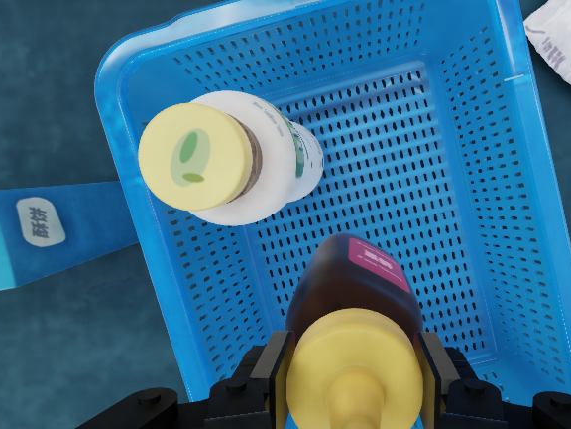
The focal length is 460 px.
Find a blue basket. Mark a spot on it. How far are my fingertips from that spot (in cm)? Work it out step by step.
Where the fingertips would meet: at (354, 366), depth: about 14.8 cm
Blue basket: at (146, 58), depth: about 28.8 cm
Forward = object depth - fingertip depth = 28.8 - 14.8 = 14.0 cm
Right of the fingertips: about -13.1 cm
Down from the fingertips: about -14.8 cm
Distance = sqrt(forward^2 + right^2 + down^2) = sqrt(14.0^2 + (-13.1)^2 + (-14.8)^2) = 24.2 cm
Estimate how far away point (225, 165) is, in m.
0.169
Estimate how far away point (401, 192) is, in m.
0.390
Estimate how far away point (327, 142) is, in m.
0.387
